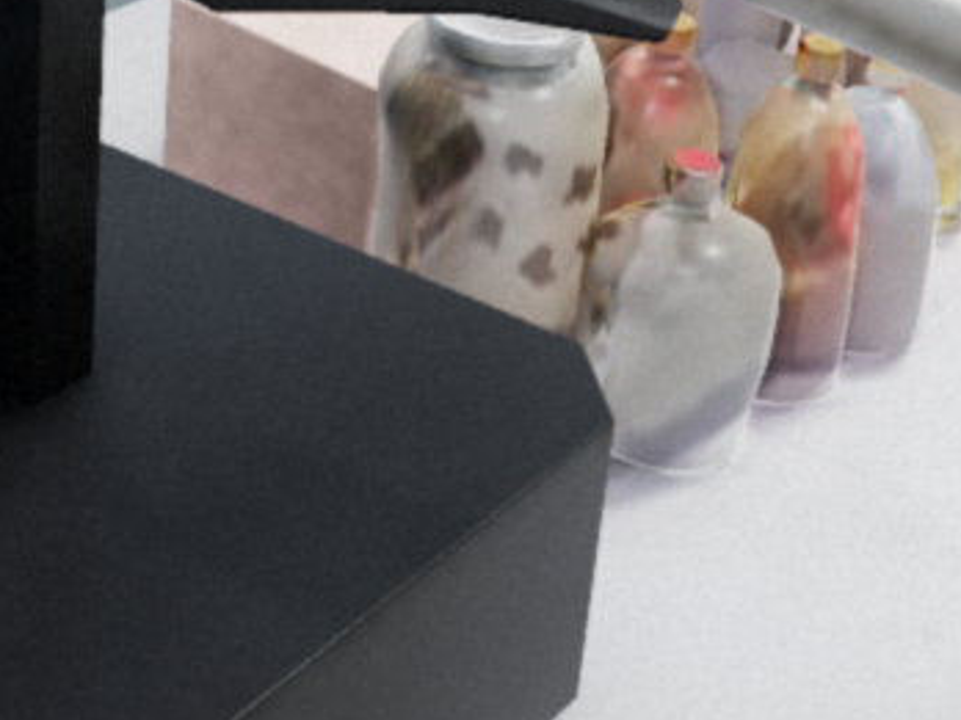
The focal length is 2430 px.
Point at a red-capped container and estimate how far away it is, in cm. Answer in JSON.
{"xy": [705, 321], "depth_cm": 181.1}
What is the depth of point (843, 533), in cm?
182.3
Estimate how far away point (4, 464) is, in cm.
134.7
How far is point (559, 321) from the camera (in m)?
1.861
